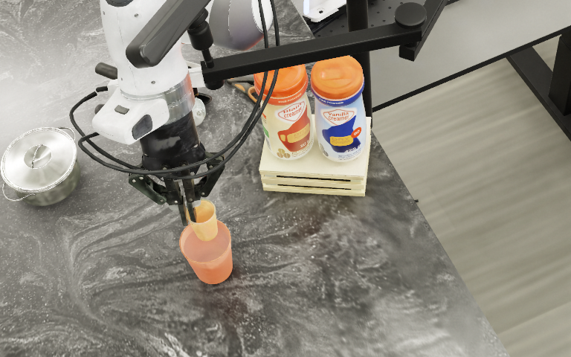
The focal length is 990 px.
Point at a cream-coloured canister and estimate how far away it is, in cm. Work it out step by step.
Position in the image: (292, 143)
Endpoints: (261, 121), (312, 116)
Size in the image = sqrt((312 - 261)^2 + (121 - 116)^2) = 51 px
Real size: about 7.4 cm
Distance = focal length * real size / size in the image = 990 * 7.4 / 51 = 143.6 cm
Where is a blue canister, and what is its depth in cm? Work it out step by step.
Position in the image: (346, 129)
Endpoints: (315, 122), (366, 118)
Size in the image = sqrt((366 - 315)^2 + (122 - 118)^2) = 51 px
Real size: about 7.4 cm
Distance = focal length * real size / size in the image = 990 * 7.4 / 51 = 143.6 cm
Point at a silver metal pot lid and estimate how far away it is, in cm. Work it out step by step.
Position in the image: (49, 161)
Endpoints: (3, 177), (75, 141)
Size in the image = sqrt((75 - 3)^2 + (177 - 141)^2) = 80 px
Real size: about 12.4 cm
Distance = focal length * real size / size in the image = 990 * 12.4 / 80 = 153.4 cm
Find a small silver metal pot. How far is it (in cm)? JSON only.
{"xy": [37, 199], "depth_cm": 155.3}
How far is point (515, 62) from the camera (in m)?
2.786
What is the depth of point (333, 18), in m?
1.936
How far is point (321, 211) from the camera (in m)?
1.523
